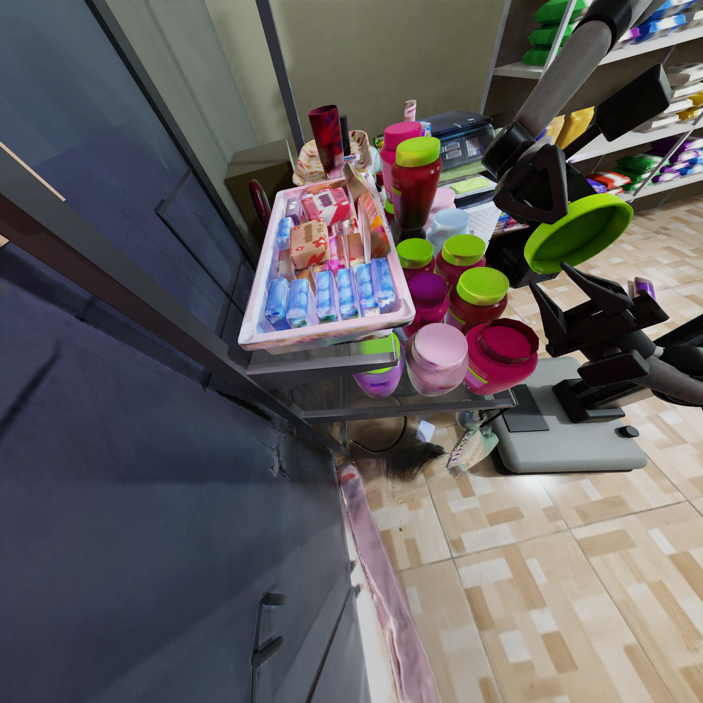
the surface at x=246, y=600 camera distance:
11.1 inches.
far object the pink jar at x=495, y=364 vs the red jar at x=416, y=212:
The red jar.
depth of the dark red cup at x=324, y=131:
19.3 inches.
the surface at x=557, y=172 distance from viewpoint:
8.9 inches.
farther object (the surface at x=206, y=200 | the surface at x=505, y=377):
The surface at x=206, y=200.
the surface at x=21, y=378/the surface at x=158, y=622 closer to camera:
The surface at x=21, y=378.
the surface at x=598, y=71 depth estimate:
39.1 inches.
